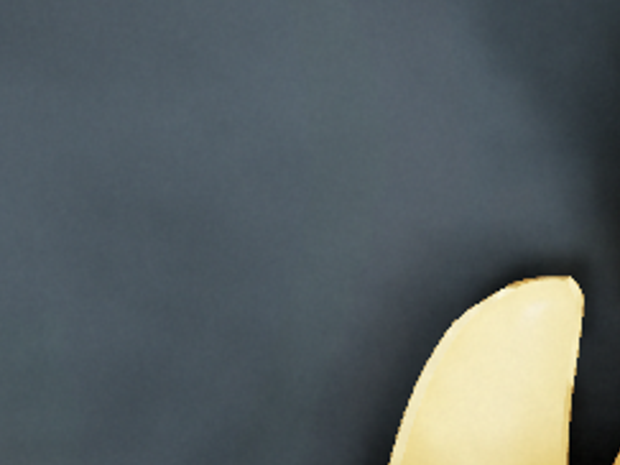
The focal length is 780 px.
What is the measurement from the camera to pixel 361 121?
0.113 m

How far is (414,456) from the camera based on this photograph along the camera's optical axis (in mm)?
113

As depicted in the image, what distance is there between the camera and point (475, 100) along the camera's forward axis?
111 mm

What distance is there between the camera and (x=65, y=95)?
115 millimetres

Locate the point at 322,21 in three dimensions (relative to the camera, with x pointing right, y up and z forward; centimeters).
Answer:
(0.2, 2.9, 11.1)

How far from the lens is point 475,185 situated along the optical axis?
11.3 cm

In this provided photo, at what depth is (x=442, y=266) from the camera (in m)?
0.116

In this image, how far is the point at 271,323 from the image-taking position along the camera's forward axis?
0.119m

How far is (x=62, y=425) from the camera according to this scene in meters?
0.124

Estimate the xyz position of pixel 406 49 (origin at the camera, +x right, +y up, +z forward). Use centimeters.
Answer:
(1.4, 2.6, 11.1)

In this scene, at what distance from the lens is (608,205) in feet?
0.369
